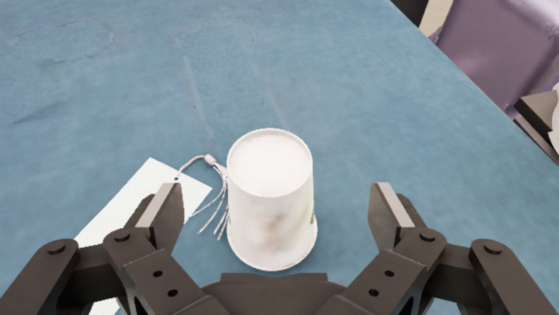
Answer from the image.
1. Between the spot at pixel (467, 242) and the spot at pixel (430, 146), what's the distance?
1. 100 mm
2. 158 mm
1
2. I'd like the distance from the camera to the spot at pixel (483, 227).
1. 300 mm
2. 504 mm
1
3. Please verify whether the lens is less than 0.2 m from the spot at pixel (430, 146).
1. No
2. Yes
1
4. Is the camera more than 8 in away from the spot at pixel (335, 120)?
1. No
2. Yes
2
